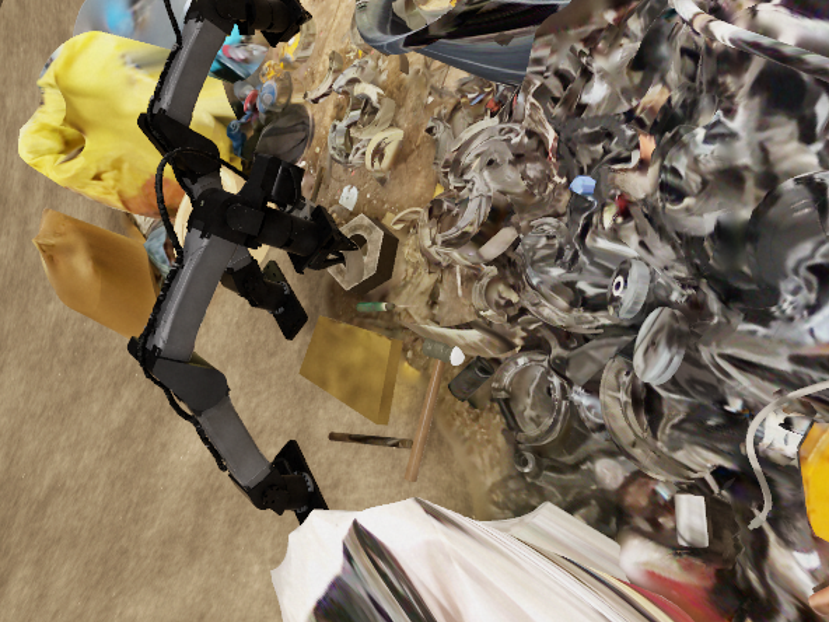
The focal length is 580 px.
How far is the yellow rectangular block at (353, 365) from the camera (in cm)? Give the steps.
Physical size ~ 13.8 cm
Endpoints: (342, 402), (365, 329)
Apparent size = sqrt((365 - 342)**2 + (402 - 329)**2) = 77 px
Depth = focal length * physical size / apparent size = 580 * 13.8 / 77 = 103.9 cm
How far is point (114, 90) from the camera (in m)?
1.312
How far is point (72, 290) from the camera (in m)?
1.344
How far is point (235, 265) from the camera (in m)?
1.137
